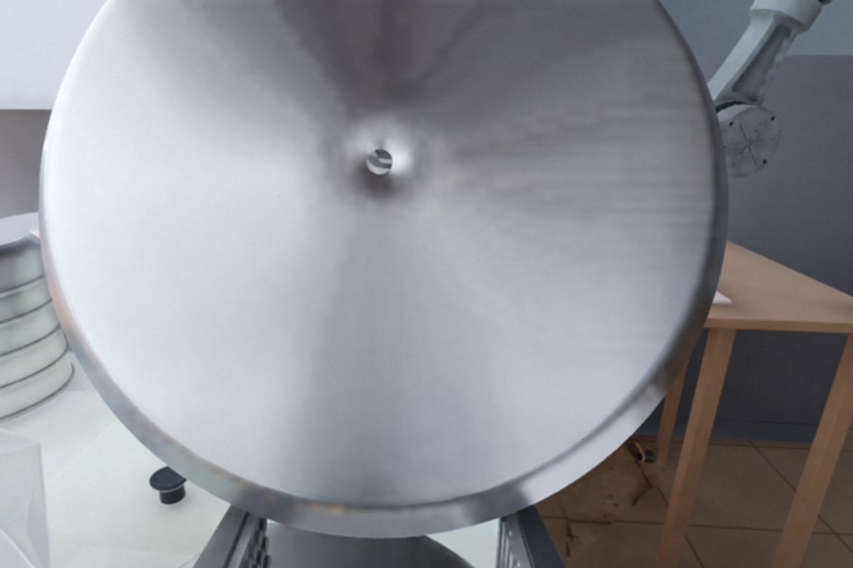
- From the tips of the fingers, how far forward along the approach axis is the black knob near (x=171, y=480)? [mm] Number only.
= 195
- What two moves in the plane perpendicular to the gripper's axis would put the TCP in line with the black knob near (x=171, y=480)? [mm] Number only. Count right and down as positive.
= -147, 124
